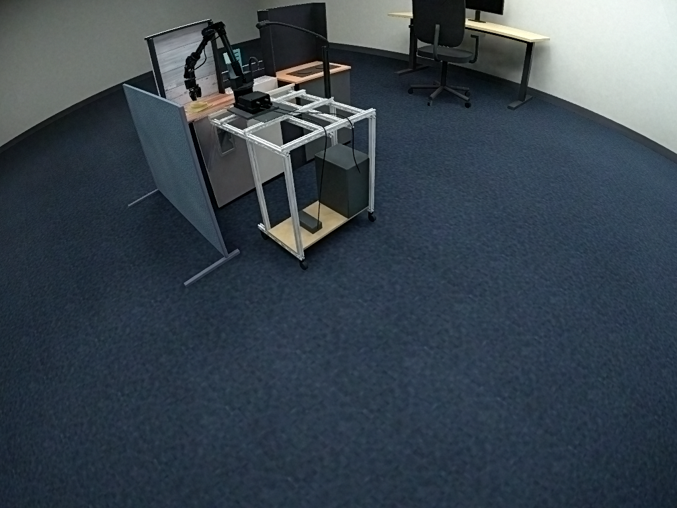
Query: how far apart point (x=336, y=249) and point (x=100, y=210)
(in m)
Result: 1.64 m
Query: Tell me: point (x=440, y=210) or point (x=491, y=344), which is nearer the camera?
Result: point (x=491, y=344)
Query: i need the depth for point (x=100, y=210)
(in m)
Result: 1.94 m
